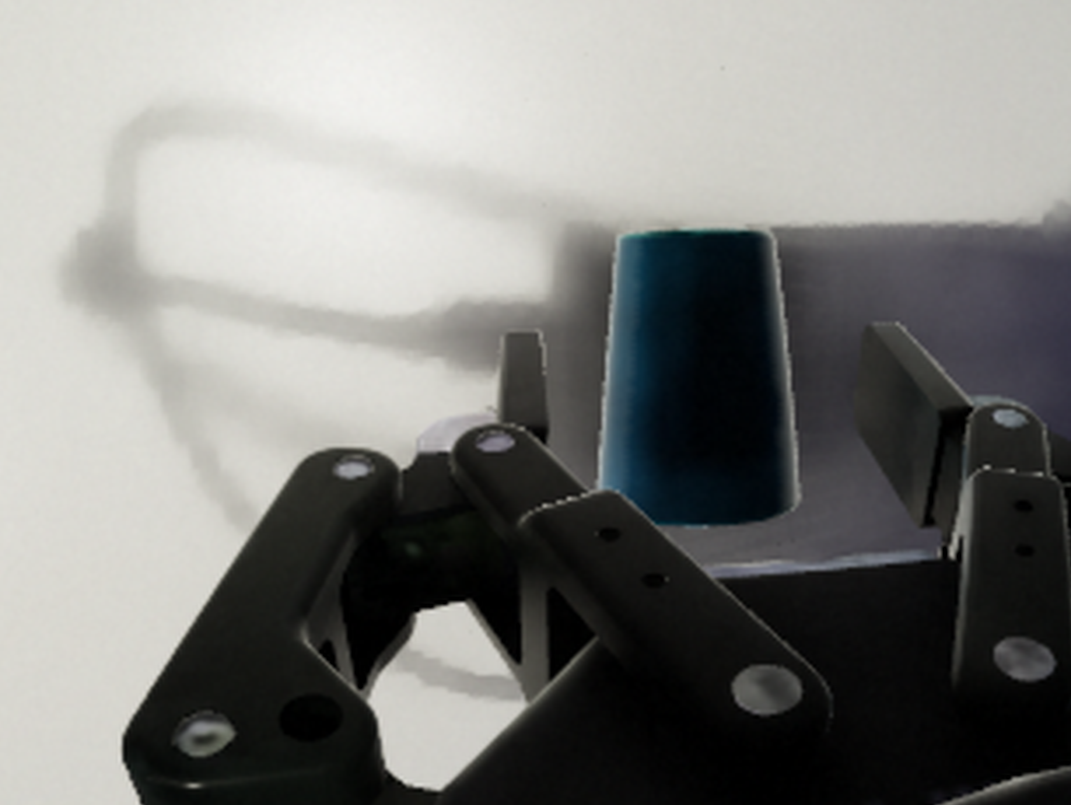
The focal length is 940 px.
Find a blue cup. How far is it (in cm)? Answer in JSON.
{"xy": [733, 393], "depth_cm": 16.4}
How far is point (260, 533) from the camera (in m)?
0.103
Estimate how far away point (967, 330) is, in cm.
20.1
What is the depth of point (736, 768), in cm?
7.1
